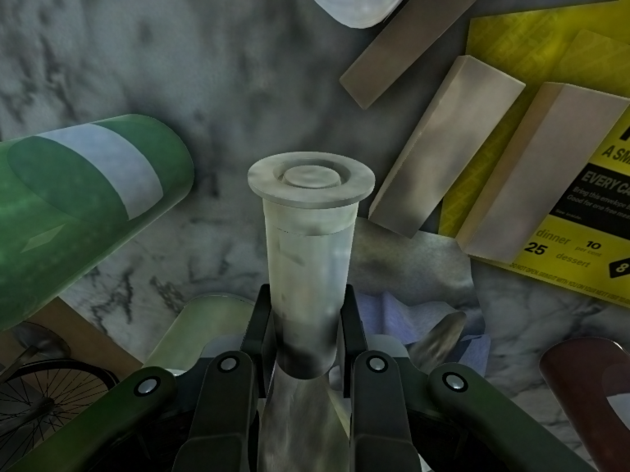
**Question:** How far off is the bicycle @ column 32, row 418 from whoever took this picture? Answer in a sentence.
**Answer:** The camera is separated from the bicycle @ column 32, row 418 by 52.7 in.

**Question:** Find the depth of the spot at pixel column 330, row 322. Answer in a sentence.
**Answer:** The distance between the lens and the spot at pixel column 330, row 322 is 3.8 in.

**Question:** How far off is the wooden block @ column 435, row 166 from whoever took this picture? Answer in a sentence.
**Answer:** The camera is separated from the wooden block @ column 435, row 166 by 4.8 in.

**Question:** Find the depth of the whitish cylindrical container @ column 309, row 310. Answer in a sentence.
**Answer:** In camera coordinates, the whitish cylindrical container @ column 309, row 310 has a depth of 3.5 in.

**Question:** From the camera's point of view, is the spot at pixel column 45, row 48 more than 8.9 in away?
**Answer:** no

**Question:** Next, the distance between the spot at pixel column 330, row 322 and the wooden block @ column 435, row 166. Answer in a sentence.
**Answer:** The straight-line distance between the spot at pixel column 330, row 322 and the wooden block @ column 435, row 166 is 3.1 in.

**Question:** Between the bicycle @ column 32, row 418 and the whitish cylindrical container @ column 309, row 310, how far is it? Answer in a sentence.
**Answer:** The real-world distance between the whitish cylindrical container @ column 309, row 310 and the bicycle @ column 32, row 418 is approximately 79.2 in.

